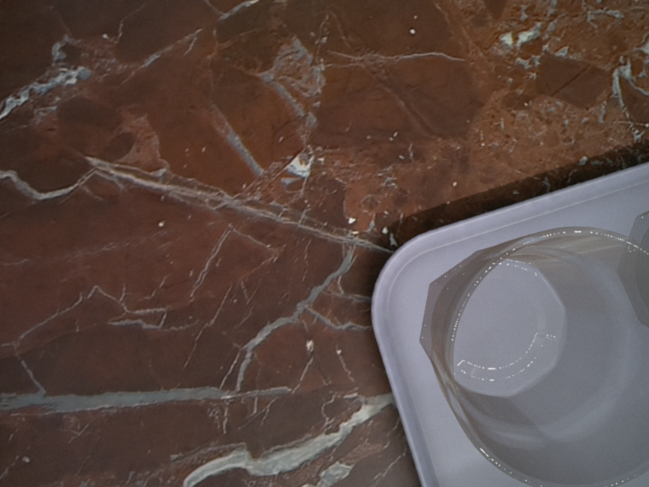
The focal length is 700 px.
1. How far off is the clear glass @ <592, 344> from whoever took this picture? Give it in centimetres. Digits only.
28.0
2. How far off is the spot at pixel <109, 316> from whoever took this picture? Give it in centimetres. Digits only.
30.5
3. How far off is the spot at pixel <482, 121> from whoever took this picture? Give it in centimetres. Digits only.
31.4
